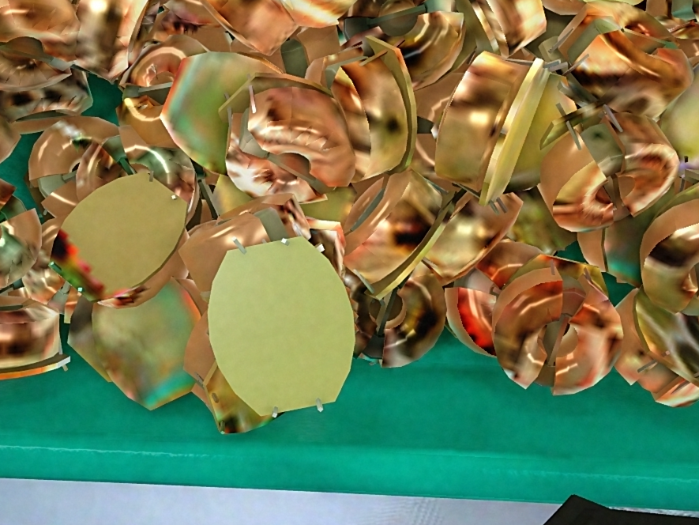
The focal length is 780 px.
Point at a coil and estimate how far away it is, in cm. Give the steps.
Position in the image: (261, 327)
Edges: (280, 240), (282, 411)
Size in the image = √((282 - 280)² + (411 - 240)²) = 171 px
Physical size ≈ 3.3 cm
Depth = focal length × physical size / size in the image = 780 × 3.3 / 171 = 15.1 cm
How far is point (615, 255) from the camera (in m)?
0.192
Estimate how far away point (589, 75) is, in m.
0.172
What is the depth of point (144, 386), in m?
0.187
